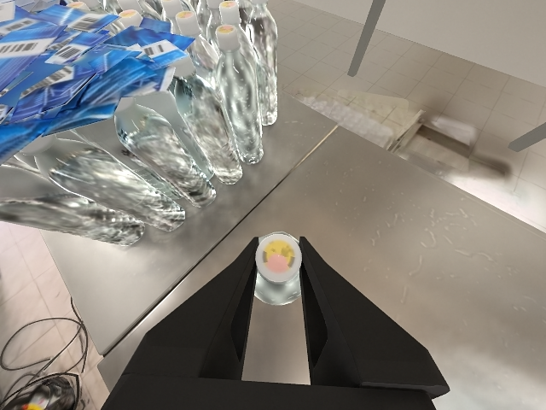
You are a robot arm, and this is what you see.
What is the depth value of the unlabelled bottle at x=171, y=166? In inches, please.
The depth is 9.5 inches.

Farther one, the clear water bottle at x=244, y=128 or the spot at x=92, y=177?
Looks like the clear water bottle at x=244, y=128.

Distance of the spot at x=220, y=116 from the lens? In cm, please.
About 25.0 centimetres from the camera.

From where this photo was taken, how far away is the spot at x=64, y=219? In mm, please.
About 223 millimetres.

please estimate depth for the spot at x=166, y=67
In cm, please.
About 16.5 centimetres from the camera.

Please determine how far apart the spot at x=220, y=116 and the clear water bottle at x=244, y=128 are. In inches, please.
~2.9 inches

